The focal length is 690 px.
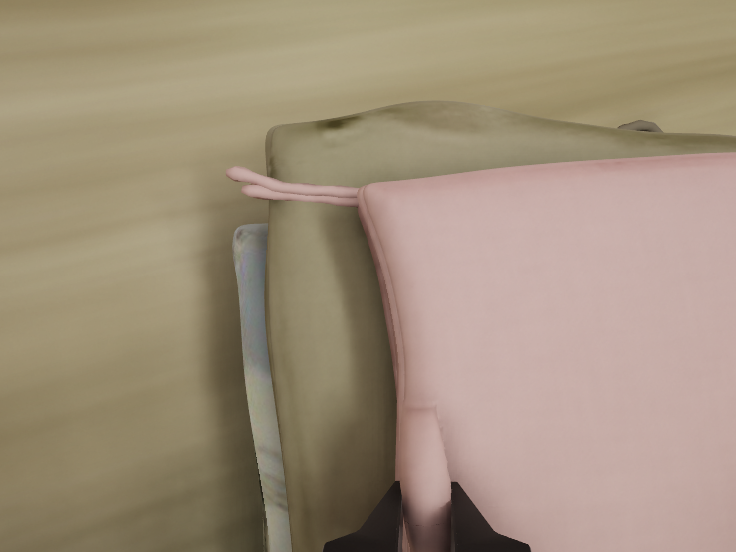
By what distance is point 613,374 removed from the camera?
0.15m

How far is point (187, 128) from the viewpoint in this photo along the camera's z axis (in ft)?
0.82

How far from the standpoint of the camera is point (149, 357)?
0.24 metres

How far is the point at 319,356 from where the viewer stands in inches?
7.03

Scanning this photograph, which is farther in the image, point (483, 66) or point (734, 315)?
point (483, 66)

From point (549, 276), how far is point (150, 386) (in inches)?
5.78

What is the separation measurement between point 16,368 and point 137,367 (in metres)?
0.04

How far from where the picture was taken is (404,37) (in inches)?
11.02

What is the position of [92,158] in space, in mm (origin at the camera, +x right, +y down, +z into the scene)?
(-93, -40, 241)

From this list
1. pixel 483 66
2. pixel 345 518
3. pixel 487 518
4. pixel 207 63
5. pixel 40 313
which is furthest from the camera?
pixel 483 66

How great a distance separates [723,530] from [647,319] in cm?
5.2

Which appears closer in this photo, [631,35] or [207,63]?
[207,63]

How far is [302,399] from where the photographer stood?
178mm

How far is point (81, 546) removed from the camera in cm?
22.6

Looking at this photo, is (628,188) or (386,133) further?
(386,133)

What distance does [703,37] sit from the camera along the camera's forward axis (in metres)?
0.33

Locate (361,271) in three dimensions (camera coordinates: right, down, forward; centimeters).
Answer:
(-0.2, -0.1, 18.2)

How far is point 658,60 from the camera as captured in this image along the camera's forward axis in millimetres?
317

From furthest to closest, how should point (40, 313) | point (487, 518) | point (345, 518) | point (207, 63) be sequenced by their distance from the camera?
point (207, 63), point (40, 313), point (345, 518), point (487, 518)

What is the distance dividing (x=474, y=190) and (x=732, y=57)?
0.834ft

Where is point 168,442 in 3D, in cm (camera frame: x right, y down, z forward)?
(-6.7, 5.6, 23.7)

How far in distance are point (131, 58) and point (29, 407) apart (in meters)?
0.12

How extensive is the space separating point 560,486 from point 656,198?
2.76 inches
